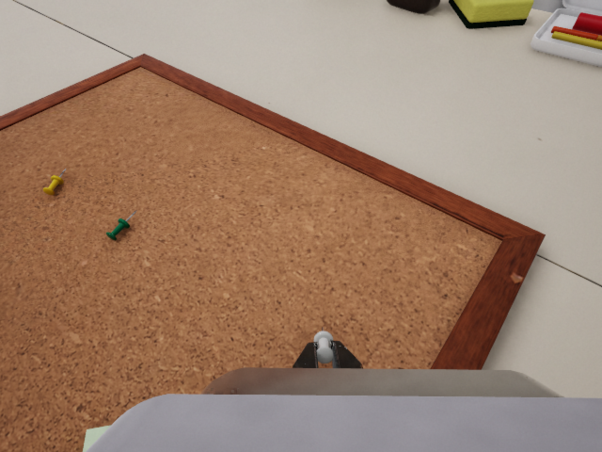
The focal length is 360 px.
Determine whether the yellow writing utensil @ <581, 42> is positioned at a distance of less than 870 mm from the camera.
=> yes
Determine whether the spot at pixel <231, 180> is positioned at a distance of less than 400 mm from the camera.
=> yes
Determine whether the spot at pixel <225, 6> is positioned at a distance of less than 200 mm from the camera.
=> no
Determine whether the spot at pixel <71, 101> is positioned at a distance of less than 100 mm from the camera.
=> no
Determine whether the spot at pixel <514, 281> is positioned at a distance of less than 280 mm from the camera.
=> yes
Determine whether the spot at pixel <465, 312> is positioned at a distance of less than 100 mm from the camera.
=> no
